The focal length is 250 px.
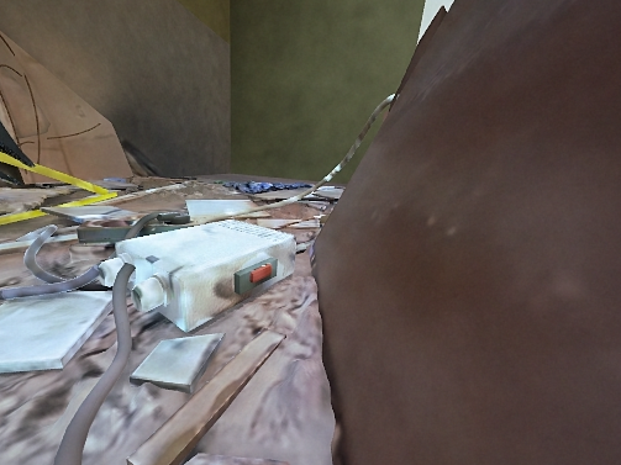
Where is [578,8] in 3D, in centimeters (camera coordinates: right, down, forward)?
(12.1, -10.2, 12.4)

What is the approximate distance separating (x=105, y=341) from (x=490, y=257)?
0.258 metres

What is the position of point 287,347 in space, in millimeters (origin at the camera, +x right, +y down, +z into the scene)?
(-21, 91, 191)

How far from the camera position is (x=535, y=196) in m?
0.097

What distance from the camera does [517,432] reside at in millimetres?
68

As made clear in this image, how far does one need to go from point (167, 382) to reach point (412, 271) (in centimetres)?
16.3

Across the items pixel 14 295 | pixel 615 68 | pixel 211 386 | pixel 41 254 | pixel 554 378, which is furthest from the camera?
pixel 41 254

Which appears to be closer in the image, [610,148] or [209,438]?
[610,148]

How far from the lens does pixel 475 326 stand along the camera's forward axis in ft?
0.302

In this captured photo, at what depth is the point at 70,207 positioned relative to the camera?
0.445 metres

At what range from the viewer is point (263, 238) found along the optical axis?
291mm

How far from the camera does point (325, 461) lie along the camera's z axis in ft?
0.404

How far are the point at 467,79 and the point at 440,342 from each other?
0.187m

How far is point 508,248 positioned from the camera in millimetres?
96

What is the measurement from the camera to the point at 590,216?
78mm

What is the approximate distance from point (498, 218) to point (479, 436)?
7.7 cm

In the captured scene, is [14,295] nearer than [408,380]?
No
